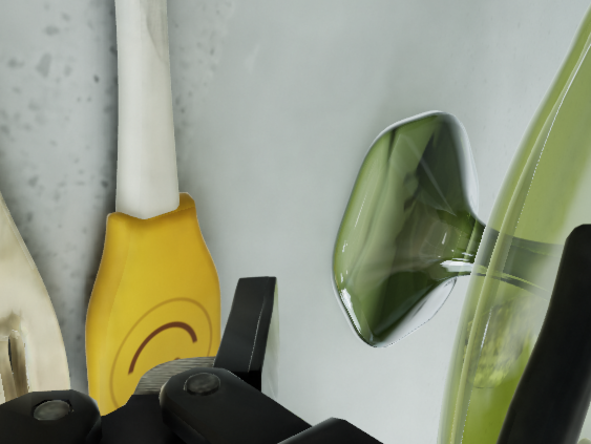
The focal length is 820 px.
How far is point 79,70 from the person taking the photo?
0.242m

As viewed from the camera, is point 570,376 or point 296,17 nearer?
point 570,376

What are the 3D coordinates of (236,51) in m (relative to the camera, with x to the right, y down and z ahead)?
(-0.020, -0.059, 0.289)

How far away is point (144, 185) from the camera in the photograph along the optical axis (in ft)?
0.830

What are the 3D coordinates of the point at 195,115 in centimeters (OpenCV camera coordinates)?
(-3.4, -3.6, 28.1)

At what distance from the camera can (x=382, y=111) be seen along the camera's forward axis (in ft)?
1.202

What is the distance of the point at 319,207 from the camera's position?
0.348 m

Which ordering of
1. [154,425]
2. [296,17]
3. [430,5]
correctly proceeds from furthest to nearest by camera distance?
[430,5], [296,17], [154,425]

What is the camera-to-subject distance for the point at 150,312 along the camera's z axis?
26.8 centimetres

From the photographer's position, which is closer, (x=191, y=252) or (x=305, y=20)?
(x=191, y=252)

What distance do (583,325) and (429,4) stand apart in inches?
7.20

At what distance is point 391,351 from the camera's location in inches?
16.77

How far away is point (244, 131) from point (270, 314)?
0.172 meters

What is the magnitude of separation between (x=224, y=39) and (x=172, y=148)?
0.161 ft

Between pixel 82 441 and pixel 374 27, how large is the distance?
27.5 centimetres

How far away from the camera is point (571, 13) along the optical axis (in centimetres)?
49.5

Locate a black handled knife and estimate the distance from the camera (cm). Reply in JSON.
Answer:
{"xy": [564, 375], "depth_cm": 24.7}

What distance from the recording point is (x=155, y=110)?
0.811ft
